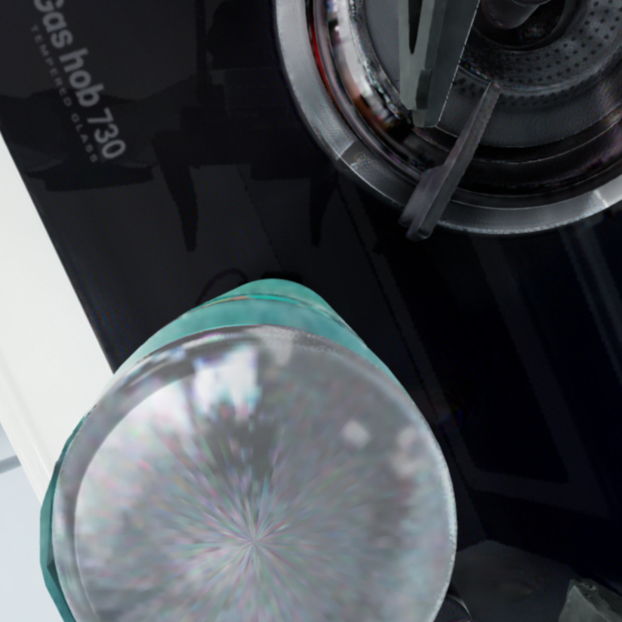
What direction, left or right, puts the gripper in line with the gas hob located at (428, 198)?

Right.

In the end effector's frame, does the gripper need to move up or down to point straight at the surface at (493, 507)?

Down.

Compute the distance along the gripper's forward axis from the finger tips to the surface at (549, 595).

173 millimeters.

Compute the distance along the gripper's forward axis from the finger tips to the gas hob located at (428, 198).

192 millimeters.

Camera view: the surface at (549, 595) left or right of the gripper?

Right.

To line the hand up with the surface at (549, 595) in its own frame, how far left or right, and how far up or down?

143 millimeters to the right, then 173 millimeters down.

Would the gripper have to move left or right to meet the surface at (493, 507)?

Right.

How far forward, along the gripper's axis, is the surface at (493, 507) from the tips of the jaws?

188 millimeters.

